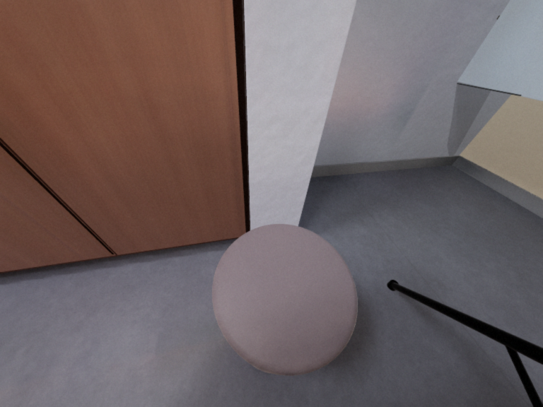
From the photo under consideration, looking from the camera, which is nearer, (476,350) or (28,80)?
(28,80)

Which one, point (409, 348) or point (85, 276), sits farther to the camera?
point (85, 276)

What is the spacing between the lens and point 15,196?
0.41 metres

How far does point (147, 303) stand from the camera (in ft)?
1.90

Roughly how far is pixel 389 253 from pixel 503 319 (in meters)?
0.37

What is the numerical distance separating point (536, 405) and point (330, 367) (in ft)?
1.19

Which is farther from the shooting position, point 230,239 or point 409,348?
point 230,239

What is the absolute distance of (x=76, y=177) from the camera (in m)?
0.41

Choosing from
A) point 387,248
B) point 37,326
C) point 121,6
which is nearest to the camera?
point 121,6

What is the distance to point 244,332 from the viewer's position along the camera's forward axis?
275 mm

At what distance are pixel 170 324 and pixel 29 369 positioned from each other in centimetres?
32.4

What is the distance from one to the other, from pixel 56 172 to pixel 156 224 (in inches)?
9.41

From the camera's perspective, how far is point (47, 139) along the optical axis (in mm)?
347

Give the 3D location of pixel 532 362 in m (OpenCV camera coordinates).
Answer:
(0.769, 0.469, 0.532)

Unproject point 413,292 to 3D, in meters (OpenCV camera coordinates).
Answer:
(0.421, 0.264, 0.534)

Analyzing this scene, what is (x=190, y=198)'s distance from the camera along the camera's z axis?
519 millimetres

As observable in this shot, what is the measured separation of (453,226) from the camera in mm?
914

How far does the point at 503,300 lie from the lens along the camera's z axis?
2.161 feet

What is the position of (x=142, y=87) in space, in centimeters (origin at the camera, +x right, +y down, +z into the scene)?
(-23.3, -20.9, 32.6)

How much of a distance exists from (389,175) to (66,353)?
1647 mm

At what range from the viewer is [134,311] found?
1.846 ft

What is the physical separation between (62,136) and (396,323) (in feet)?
3.24

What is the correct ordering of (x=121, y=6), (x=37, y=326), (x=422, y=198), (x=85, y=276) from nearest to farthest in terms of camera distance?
(x=121, y=6), (x=37, y=326), (x=85, y=276), (x=422, y=198)
